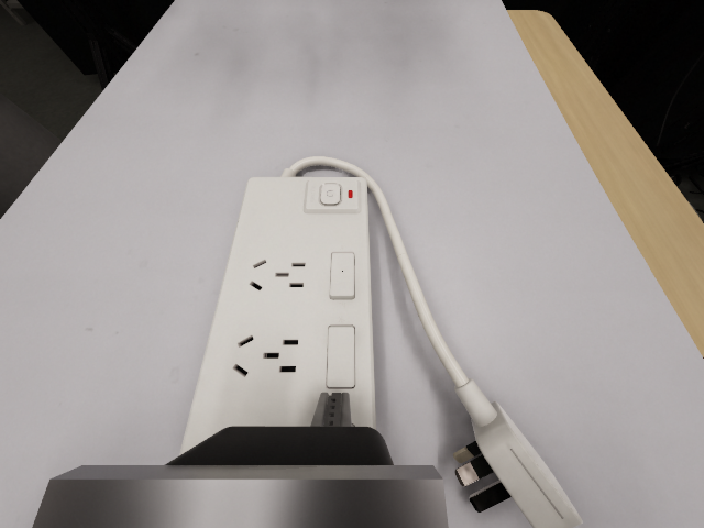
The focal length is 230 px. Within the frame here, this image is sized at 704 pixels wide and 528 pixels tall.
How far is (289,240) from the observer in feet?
0.472

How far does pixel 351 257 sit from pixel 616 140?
332 millimetres

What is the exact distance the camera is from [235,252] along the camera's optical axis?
5.52 inches

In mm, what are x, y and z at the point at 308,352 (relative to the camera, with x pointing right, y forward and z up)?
(-22, 117, -45)

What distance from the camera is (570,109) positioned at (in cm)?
26.8

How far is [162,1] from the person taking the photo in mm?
1090

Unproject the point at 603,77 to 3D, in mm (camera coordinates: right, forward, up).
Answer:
(1165, 1056, 864)

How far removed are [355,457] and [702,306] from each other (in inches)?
11.84

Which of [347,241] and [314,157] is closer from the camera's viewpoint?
[347,241]

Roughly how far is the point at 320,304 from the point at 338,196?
2.93 inches

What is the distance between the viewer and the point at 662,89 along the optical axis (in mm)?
850

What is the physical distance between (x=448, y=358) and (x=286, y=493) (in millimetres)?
120

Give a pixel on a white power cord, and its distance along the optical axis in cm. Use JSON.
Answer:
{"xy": [523, 481], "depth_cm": 8.8}

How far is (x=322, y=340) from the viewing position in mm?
119

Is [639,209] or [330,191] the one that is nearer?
[330,191]

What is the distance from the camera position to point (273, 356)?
0.121m

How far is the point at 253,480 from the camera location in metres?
0.016
